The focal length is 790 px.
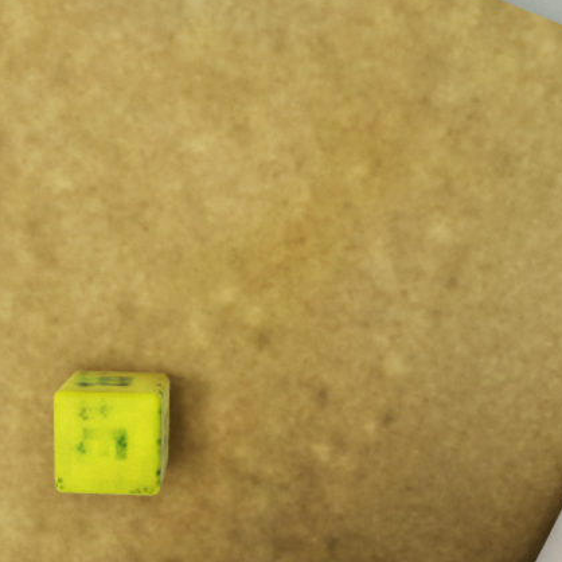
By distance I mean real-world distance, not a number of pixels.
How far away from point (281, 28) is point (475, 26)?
67mm

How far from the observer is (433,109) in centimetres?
29.2

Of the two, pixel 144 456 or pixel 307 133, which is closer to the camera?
pixel 144 456

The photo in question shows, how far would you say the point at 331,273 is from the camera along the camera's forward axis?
0.296 metres

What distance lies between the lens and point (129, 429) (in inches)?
10.26

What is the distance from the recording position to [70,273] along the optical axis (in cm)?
29.1

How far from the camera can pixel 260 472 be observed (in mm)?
302

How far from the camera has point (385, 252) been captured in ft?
0.973

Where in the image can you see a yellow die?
[127, 448]

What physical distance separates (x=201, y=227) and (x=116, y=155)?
4.0 cm

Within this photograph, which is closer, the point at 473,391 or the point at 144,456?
the point at 144,456

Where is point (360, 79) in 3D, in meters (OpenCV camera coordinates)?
(0.028, -0.070, 0.290)

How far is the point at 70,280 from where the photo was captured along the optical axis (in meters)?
0.291

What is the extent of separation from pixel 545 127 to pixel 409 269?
68 mm

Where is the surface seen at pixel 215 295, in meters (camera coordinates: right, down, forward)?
(-0.024, 0.005, 0.295)

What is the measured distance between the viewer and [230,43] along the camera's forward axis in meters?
0.286

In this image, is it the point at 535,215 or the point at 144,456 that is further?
the point at 535,215

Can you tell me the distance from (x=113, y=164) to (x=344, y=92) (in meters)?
0.086
